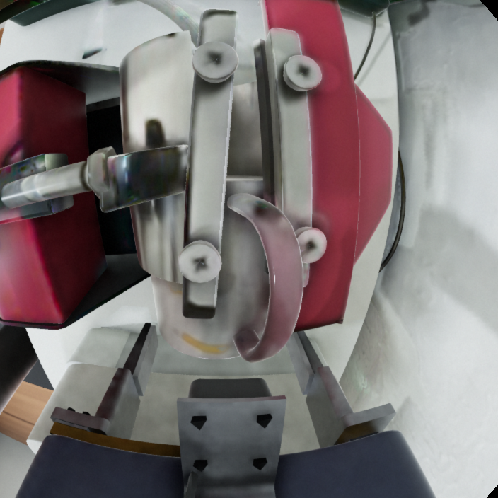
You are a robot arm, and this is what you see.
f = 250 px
Question: Say whether I should move up or down, in my camera's view, to point at the spot at pixel column 86, row 373. Reply in plain English.
Answer: Move down in the image.

Question: Going by the picture from the wrist, should the gripper shift up or shift down to point at the spot at pixel column 95, row 298? Reply in plain English.
Answer: Up, in the image.

Question: You're looking through the wrist camera. How would you move to aim straight at the spot at pixel column 122, row 275? Give it in mm. Reply in plain English.
Answer: Correction is 82 mm left and 24 mm up.

Question: Along the direction of approach, how far does the spot at pixel column 95, row 298 lie ahead of the tips? Give it in mm. Reply in plain English.
Answer: Around 9 mm forward.

Question: My fingers vs the spot at pixel column 95, row 298: how far apart, left to right? Give it in mm. Reply in plain English.
Answer: Roughly 91 mm left for the spot at pixel column 95, row 298.

Question: What side-to-side motion aligns the claw with the spot at pixel column 86, row 373? Give it in mm. Reply in plain English.
Answer: From here, 137 mm left.

